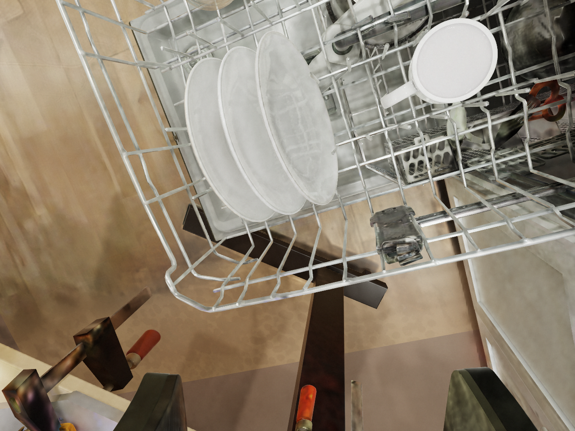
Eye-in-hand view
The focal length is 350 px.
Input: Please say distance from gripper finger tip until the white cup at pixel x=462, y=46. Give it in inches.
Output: Around 15.4 inches, I'd say.
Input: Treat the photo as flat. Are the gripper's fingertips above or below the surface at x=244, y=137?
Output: The gripper's fingertips appear below the surface at x=244, y=137 in the photo.
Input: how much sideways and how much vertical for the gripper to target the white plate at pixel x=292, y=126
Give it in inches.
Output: Needs 0.0 inches left and 1.8 inches up to point at the white plate at pixel x=292, y=126.
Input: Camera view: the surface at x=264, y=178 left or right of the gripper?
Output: Left, judging by the image.
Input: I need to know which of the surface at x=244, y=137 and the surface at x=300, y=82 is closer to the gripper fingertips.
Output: The surface at x=244, y=137, it's closer.
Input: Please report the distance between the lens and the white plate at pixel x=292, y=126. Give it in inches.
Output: 15.9 inches.
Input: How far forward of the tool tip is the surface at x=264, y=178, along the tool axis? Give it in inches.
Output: Approx. 13.2 inches.
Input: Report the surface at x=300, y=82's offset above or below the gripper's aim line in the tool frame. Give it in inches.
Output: The TCP, moving up or down in gripper coordinates to center on the surface at x=300, y=82, needs to go 3.8 inches up.
